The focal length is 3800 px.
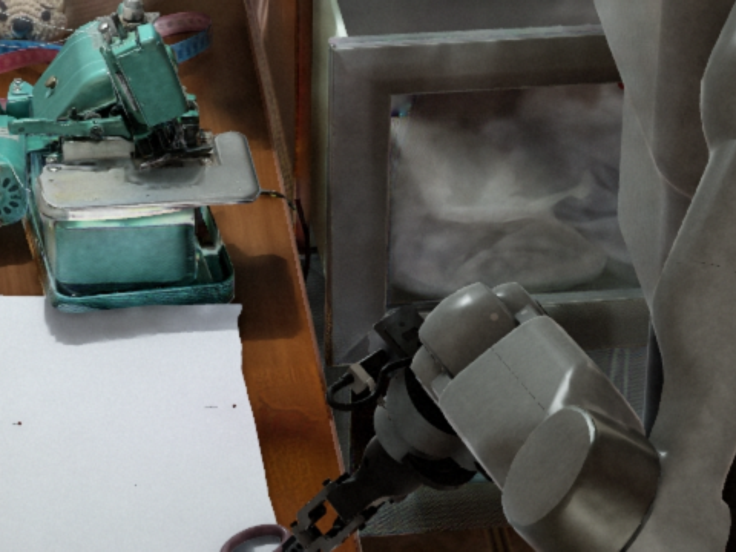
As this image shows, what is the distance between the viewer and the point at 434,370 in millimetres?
2570

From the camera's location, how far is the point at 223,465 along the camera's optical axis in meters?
2.954

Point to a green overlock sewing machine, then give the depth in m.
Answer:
(118, 103), 3.133 m

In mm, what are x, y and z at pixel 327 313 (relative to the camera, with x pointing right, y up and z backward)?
(-36, -33, -3349)

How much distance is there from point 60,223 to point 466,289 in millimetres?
598

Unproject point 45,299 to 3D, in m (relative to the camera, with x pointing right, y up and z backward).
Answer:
(-0.267, -0.020, -3.137)

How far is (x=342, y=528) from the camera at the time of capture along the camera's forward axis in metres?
2.832

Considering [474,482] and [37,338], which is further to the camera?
[474,482]

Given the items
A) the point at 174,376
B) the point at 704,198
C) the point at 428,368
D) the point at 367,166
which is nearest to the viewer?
the point at 704,198

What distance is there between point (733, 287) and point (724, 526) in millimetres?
147

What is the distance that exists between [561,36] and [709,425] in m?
1.028

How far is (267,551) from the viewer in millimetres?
2859

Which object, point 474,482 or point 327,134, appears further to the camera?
point 474,482

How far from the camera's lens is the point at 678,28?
246.9 cm

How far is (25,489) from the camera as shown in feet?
9.581

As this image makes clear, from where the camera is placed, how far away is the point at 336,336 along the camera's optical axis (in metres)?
3.361

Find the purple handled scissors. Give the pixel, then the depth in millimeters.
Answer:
[272, 529], 2869 millimeters

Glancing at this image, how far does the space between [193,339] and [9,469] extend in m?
0.229

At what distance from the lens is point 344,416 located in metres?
3.655
